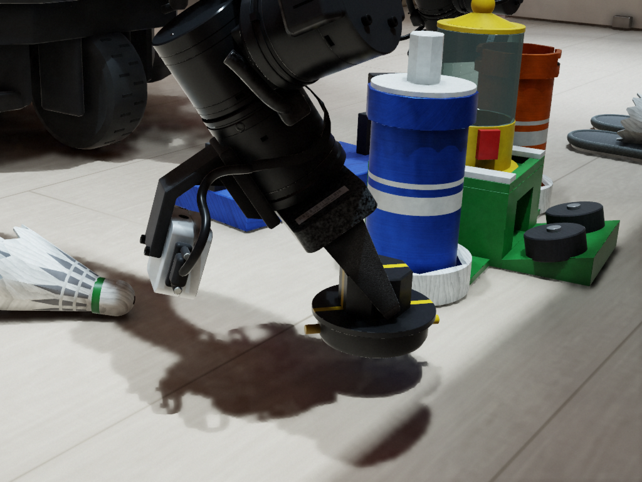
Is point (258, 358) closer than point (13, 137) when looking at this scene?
Yes

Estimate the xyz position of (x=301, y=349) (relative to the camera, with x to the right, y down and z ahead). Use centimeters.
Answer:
(-1.3, 7.3, 64.5)

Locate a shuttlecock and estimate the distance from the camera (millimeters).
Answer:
(31, 275), 656 millimeters

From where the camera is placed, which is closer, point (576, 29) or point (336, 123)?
point (336, 123)

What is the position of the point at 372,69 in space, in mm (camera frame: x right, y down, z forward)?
(93, -306, 1714)

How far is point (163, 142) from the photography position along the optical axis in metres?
1.162

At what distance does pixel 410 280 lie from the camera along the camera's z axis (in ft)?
1.929

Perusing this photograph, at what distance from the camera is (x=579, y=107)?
4.806 ft

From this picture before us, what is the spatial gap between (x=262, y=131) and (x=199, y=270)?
0.286 feet

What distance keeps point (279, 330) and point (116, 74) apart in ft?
1.536

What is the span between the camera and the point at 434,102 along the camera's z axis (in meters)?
0.672

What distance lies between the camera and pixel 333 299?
60.6cm

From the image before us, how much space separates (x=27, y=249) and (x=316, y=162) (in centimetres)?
24.4

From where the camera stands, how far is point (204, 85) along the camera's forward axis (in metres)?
0.501

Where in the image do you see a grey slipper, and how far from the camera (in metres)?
(629,152), 1.156 metres

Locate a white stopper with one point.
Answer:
[420,52]

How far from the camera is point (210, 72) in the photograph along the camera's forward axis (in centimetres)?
49.6

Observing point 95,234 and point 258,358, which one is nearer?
point 258,358

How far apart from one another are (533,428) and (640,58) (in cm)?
159.8

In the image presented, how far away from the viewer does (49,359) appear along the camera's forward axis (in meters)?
0.617
